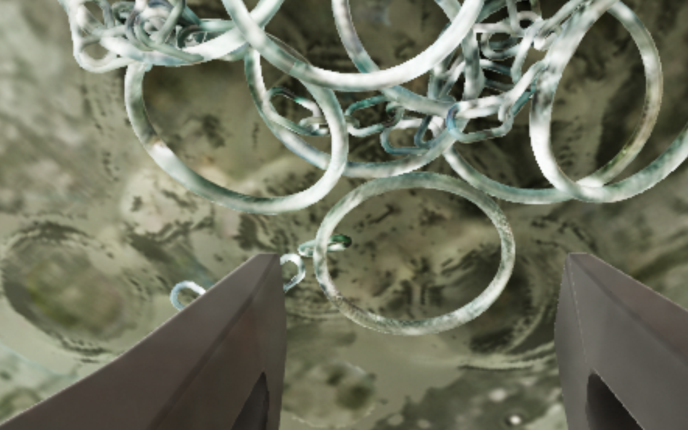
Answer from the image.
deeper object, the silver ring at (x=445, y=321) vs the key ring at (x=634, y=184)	The silver ring.
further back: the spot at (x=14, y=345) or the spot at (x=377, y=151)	The spot at (x=14, y=345).
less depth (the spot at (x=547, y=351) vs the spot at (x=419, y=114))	The spot at (x=419, y=114).
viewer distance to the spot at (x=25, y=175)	0.09 metres.
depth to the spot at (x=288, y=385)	0.11 metres.
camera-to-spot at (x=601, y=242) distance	0.09 metres.
